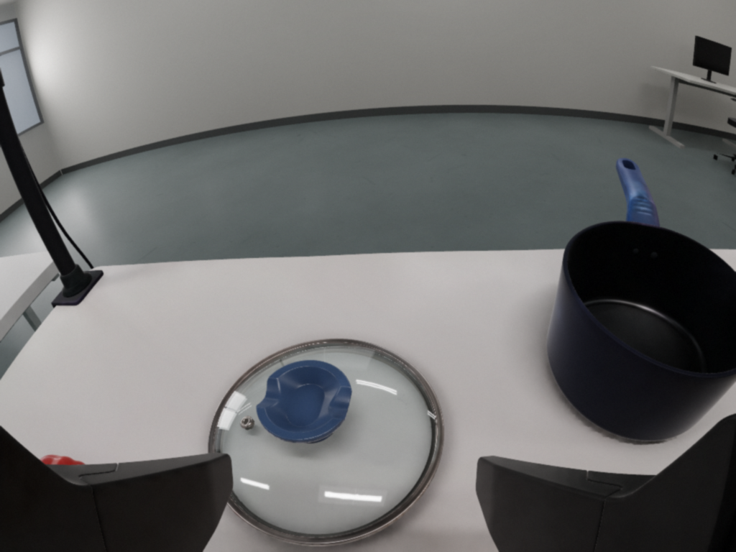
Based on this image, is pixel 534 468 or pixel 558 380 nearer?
pixel 534 468

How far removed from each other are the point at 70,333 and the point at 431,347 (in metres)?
0.425

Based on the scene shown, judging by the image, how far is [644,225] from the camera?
27.1 cm

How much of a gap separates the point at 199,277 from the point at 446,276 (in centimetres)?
28.7

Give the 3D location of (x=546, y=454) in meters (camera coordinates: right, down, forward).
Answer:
(0.121, 0.121, 0.220)

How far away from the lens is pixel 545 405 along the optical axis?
0.821 ft

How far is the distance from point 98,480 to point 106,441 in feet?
0.973

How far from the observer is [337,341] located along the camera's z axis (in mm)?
314

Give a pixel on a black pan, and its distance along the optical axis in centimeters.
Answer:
(643, 290), 30.0 centimeters

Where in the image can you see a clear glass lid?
(366,417)

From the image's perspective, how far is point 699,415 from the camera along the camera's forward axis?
175 millimetres

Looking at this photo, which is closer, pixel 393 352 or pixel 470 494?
pixel 470 494

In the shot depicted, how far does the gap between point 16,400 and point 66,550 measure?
1.458ft

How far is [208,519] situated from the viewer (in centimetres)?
6.9

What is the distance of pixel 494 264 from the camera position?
0.390 m

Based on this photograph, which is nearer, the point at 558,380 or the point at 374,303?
the point at 558,380

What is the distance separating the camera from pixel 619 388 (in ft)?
0.627

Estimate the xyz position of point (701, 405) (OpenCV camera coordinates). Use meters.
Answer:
(0.210, 0.081, 0.164)

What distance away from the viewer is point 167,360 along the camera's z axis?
324 mm
